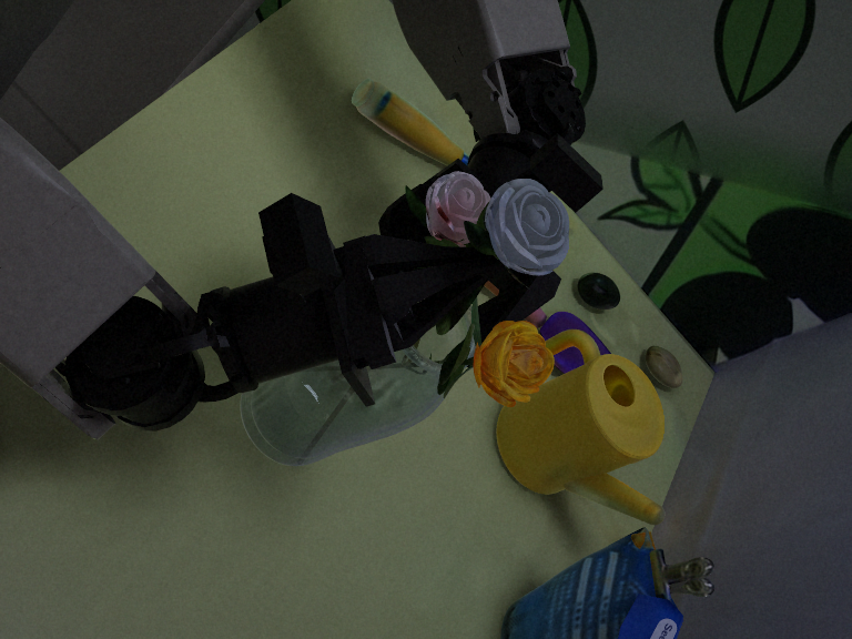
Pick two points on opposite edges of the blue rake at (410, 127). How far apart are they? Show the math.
Real size ≈ 3.3 cm
Endpoints: (401, 141), (421, 111)
Apparent size = √((421 − 401)² + (141 − 111)²) = 36 px
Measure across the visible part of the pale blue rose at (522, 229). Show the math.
Real size ≈ 5.1 cm
Endpoints: (491, 198), (558, 265)
Apparent size = √((558 − 491)² + (265 − 198)²) = 95 px
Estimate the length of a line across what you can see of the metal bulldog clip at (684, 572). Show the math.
Real size ≈ 4.6 cm
Endpoints: (652, 576), (714, 569)
Apparent size = √((714 − 652)² + (576 − 569)²) = 62 px
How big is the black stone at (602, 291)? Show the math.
Real size ≈ 4.3 cm
Endpoints: (578, 291), (618, 291)
Apparent size = 618 − 578 = 40 px
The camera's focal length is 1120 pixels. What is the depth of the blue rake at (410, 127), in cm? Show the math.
Depth = focal length × real size / apparent size = 1120 × 3.3 / 36 = 102.7 cm
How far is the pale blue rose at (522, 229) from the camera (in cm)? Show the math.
Depth = focal length × real size / apparent size = 1120 × 5.1 / 95 = 60.1 cm
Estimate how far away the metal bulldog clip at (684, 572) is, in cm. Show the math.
Depth = focal length × real size / apparent size = 1120 × 4.6 / 62 = 83.1 cm
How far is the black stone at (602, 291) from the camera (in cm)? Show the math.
Depth = focal length × real size / apparent size = 1120 × 4.3 / 40 = 120.4 cm
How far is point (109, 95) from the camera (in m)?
1.832
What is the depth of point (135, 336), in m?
0.618
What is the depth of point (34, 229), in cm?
57.1
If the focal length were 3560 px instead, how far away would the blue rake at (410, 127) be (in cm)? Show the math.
Depth = focal length × real size / apparent size = 3560 × 3.3 / 36 = 326.3 cm
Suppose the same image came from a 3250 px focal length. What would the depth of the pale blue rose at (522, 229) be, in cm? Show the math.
Depth = focal length × real size / apparent size = 3250 × 5.1 / 95 = 174.5 cm
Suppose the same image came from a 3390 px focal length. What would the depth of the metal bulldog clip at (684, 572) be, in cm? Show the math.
Depth = focal length × real size / apparent size = 3390 × 4.6 / 62 = 251.5 cm
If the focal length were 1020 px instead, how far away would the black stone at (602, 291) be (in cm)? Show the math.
Depth = focal length × real size / apparent size = 1020 × 4.3 / 40 = 109.7 cm
